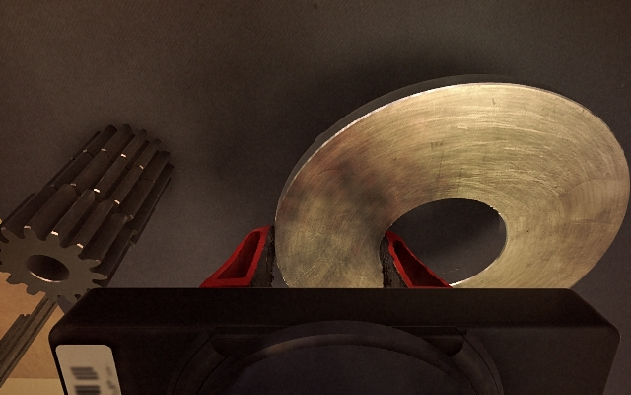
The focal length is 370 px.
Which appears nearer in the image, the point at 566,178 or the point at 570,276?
the point at 566,178

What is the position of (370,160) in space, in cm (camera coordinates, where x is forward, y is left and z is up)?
(12.7, -1.9, 1.3)

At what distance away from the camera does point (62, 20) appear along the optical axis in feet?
0.517

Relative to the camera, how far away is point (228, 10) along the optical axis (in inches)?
6.08

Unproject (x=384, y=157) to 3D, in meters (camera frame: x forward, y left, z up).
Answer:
(0.126, -0.023, 0.013)

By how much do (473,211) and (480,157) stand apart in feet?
0.335

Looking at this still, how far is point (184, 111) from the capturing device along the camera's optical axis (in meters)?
0.182

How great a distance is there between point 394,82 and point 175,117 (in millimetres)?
107

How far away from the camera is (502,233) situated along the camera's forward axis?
0.503ft

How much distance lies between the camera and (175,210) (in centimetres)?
22.2

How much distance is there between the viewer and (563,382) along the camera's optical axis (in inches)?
2.91

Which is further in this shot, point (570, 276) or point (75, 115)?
point (75, 115)

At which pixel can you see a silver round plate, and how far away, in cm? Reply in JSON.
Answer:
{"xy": [514, 122], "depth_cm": 11.8}

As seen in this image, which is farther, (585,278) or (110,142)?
(585,278)

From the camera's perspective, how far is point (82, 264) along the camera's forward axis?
0.137m

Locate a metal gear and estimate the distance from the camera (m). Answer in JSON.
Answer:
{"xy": [160, 175], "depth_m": 0.192}

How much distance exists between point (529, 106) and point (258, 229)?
0.107m

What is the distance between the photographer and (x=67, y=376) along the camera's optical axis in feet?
0.236
